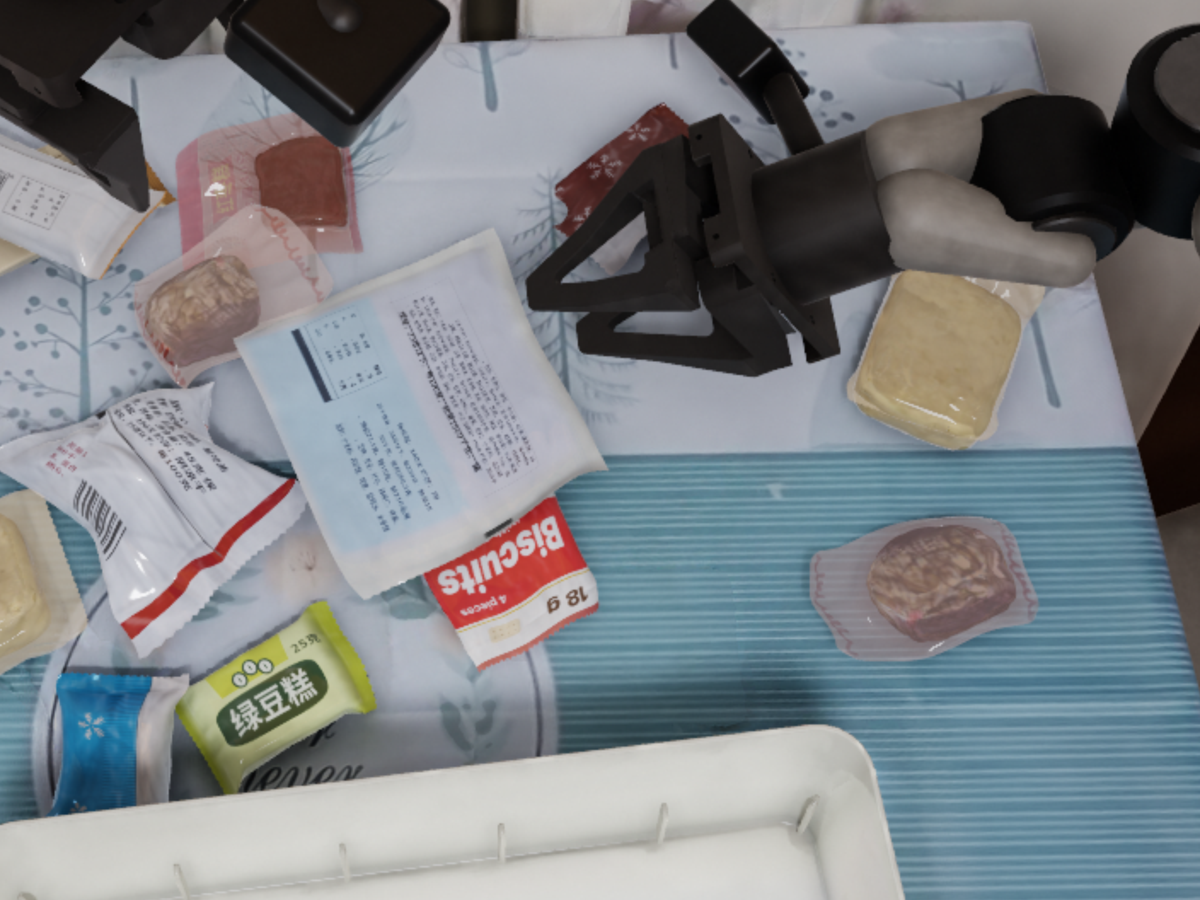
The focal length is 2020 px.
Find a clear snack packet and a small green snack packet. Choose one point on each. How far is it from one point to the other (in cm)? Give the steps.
Clear snack packet: at (946, 558), depth ≈ 83.4 cm
Small green snack packet: at (219, 718), depth ≈ 80.0 cm
Gap in the image plane ≈ 30.2 cm
Depth gap = 83.4 − 80.0 = 3.4 cm
Total distance = √(gap in the image plane² + depth gap²) = √(30.2² + 3.4²) = 30.4 cm
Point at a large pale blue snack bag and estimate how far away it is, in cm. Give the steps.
Location: (486, 432)
Edges: (295, 472), (546, 356)
Span in pixels = √((546 − 295)² + (472 − 356)²) = 277 px
True span ≈ 12.0 cm
Depth = focal length × true span / span in pixels = 2020 × 12.0 / 277 = 87.5 cm
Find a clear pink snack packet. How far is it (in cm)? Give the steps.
Location: (294, 173)
Edges: (177, 183), (354, 183)
Span in pixels = 354 − 177 = 177 px
True span ≈ 8.3 cm
Depth = focal length × true span / span in pixels = 2020 × 8.3 / 177 = 94.7 cm
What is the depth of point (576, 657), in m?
0.83
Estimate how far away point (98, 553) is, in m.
0.86
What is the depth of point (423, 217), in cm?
94.4
